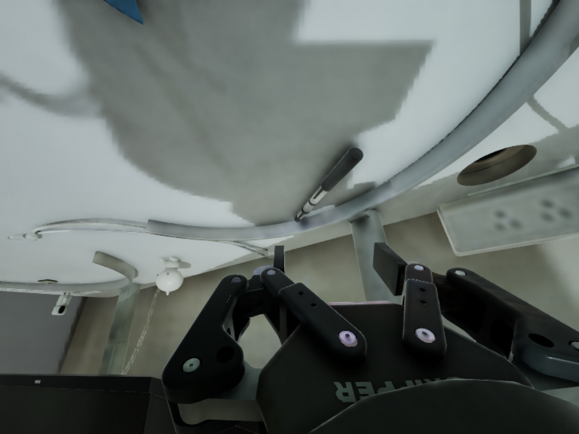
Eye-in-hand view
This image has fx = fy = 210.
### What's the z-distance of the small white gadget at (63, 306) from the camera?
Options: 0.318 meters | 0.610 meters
0.610 meters

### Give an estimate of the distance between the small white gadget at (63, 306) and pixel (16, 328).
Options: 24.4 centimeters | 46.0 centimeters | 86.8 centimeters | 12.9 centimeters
46.0 centimeters

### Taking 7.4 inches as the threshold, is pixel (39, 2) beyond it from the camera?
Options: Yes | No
No

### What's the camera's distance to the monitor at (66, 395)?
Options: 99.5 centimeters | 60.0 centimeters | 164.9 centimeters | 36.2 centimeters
36.2 centimeters

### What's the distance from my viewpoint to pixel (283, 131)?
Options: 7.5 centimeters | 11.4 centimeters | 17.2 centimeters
17.2 centimeters

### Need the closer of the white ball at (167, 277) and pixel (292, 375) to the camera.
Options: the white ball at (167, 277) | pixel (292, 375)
pixel (292, 375)

